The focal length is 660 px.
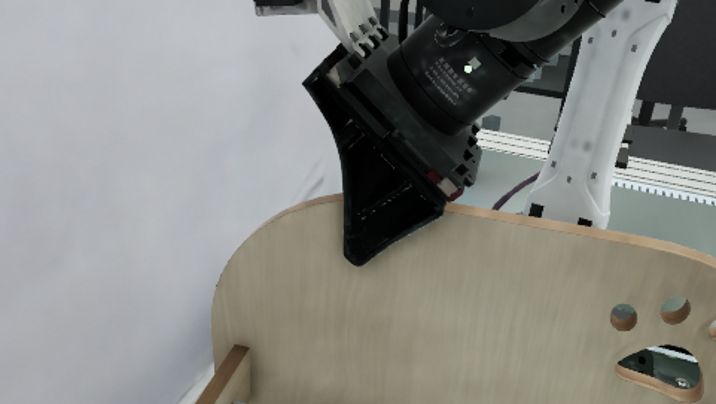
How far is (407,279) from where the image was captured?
40.4 cm

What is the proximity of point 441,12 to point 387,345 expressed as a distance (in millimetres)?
249

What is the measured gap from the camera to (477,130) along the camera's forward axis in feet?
1.277

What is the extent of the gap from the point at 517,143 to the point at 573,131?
59.3 cm

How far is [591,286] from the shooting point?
37.2 centimetres

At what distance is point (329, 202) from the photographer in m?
0.393

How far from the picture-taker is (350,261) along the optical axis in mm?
400

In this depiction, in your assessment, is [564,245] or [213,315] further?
[213,315]

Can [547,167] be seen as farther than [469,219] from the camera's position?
Yes

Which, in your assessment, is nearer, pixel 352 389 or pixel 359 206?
pixel 359 206

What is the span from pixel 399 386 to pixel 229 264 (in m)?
0.141

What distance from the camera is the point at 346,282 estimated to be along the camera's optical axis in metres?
0.418

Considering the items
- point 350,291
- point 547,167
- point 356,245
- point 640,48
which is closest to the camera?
point 356,245

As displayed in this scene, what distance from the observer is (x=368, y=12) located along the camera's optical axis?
1.205 ft

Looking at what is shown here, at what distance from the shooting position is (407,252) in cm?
39.5

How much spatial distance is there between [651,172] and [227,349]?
0.809 meters

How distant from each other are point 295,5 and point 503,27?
0.419 ft

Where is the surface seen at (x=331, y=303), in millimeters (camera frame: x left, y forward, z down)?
(17, 430, 66)

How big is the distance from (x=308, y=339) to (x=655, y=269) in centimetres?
22.2

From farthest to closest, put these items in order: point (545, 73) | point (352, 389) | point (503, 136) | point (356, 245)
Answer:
1. point (545, 73)
2. point (503, 136)
3. point (352, 389)
4. point (356, 245)

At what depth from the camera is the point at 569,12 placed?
0.269m

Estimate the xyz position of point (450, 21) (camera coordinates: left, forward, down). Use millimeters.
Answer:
(-35, 246, -68)

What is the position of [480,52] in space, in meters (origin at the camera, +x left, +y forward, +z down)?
(-0.058, 0.310, -0.070)
